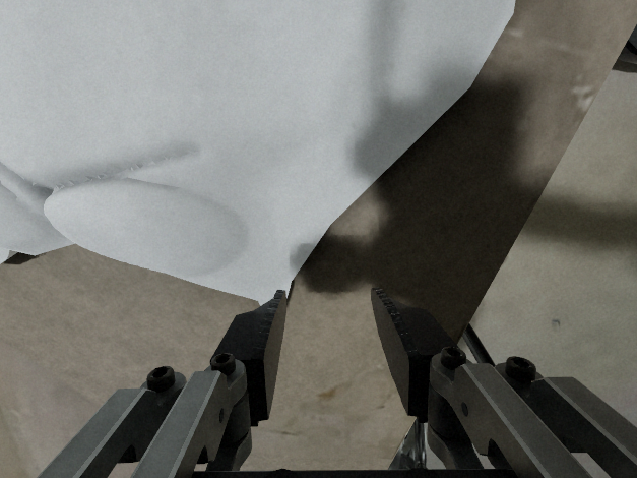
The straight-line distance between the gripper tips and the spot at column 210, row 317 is 10.1 cm.
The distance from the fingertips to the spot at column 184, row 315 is 11.4 cm.
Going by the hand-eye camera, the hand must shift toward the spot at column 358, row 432 down.
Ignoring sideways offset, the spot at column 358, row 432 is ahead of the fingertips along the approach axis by 8.9 cm.
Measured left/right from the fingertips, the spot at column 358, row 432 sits 3.1 cm to the right.
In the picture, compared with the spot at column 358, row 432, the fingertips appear higher.
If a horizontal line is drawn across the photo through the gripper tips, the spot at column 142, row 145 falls above it.
